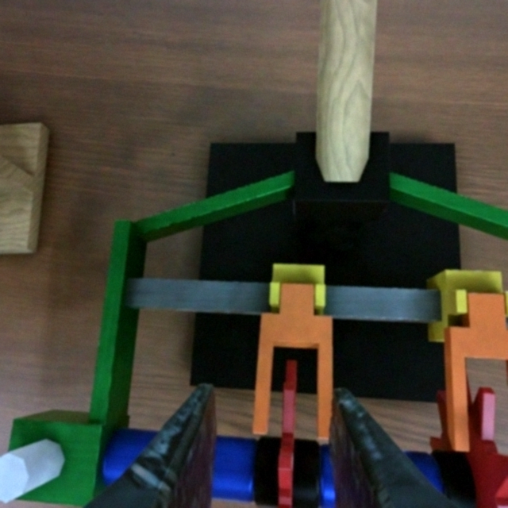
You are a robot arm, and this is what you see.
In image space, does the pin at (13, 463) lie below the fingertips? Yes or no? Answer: Yes.
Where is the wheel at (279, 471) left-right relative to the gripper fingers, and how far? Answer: 0.3 cm right, roughly.
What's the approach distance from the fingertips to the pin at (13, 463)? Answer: Estimated 2.2 cm.
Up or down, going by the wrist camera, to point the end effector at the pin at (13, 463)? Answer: Down, toward the pin at (13, 463).
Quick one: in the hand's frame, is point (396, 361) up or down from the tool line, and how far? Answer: The up/down move of the end effector in its own frame that lines it up with point (396, 361) is 10.3 cm down.
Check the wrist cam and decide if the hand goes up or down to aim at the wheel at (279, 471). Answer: The answer is down.
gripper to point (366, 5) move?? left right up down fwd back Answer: To get to point (366, 5): 3.5 cm right, 8.6 cm up and 12.5 cm forward.
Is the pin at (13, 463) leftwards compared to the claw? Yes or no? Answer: Yes.
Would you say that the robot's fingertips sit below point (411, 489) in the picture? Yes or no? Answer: No.
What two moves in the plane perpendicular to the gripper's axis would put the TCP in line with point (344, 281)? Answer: The alignment correction needed for point (344, 281) in the gripper's own frame is 4.8 cm right and 6.6 cm down.
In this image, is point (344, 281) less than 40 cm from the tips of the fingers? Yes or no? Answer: Yes.
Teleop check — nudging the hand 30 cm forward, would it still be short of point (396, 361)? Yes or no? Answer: No.
